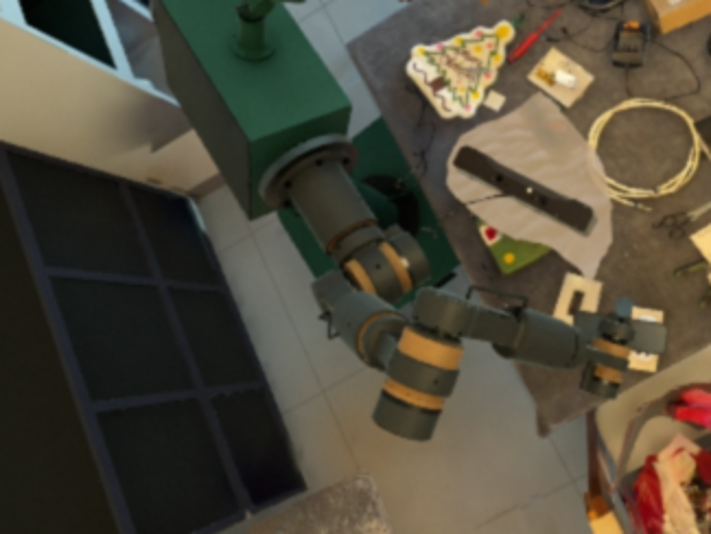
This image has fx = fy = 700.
> Of the spot at (436, 517) and the crumpled sheet at (513, 143), which one is farther from the camera?
The spot at (436, 517)
> Need to know if the spot at (248, 491) is further from the camera than the small tray box at (567, 97). Yes or no?
Yes
> quick check: the spot at (572, 270) or the spot at (392, 147) closer to cam?
The spot at (572, 270)
> Tell me how far into the scene the white coiled cable at (593, 143) sits, measured from the camera.
Approximately 1.29 metres
> Now find how far the white coiled cable at (593, 143) is from the small tray box at (567, 97).
Approximately 0.12 metres
> Distance from camera to the spot at (537, 75): does it exceed 0.64 metres? Yes or no?
Yes
> What's the camera's distance to the spot at (705, 476)?
Approximately 1.30 metres
